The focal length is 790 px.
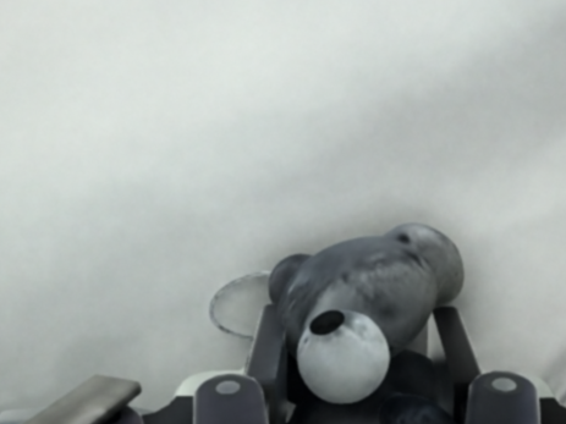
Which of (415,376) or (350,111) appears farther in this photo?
(350,111)

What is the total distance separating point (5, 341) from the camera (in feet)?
0.649

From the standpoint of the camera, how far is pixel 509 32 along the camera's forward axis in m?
0.183

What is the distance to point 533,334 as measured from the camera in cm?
19.0

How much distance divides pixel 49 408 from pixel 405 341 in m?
0.069

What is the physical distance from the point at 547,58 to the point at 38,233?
0.129 meters

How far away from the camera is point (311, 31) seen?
18.6cm

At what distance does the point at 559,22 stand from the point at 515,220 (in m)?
0.048

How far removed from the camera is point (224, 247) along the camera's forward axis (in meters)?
0.192

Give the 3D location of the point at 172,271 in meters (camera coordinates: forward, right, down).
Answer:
(0.194, -0.027, 0.014)

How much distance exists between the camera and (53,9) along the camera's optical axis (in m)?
0.189

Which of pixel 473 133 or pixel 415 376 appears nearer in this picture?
pixel 415 376

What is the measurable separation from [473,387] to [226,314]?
76mm

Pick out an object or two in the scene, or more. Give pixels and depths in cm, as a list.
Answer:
- small dark grey plush toy (361, 319): 14.9 cm

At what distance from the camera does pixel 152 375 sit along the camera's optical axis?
197 mm

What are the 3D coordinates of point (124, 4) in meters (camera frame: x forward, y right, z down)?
(0.188, -0.037, -0.049)

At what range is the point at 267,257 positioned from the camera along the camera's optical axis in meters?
0.192

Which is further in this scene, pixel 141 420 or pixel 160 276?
pixel 160 276
